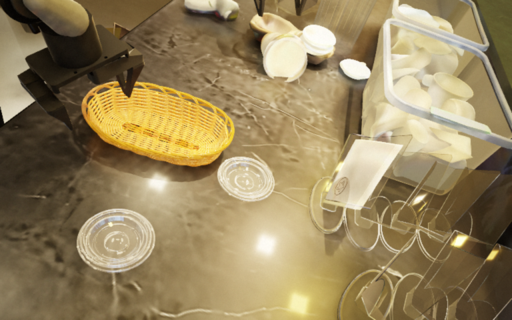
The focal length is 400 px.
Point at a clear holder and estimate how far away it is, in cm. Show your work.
Pixel: (398, 191)
Endpoints: (353, 245), (449, 154)
Span in pixels = √((449 − 353)² + (245 − 154)²) = 132 px
Physical span ≈ 18.7 cm
Distance from the camera = focal length × physical span ÷ span in pixels = 400 × 18.7 ÷ 132 = 56.7 cm
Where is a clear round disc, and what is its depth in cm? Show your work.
Pixel: (108, 231)
Endpoints: (80, 231), (150, 243)
Span in pixels = √((150 − 80)² + (243 − 231)²) = 71 px
Physical span ≈ 8.4 cm
Distance from the camera = focal length × physical span ÷ span in pixels = 400 × 8.4 ÷ 71 = 47.3 cm
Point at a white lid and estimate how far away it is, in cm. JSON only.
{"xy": [351, 70], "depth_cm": 95.6}
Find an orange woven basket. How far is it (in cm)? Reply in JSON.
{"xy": [209, 153], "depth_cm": 58.5}
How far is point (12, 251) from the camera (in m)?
0.463
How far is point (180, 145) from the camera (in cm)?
65.3
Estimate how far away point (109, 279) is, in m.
0.469
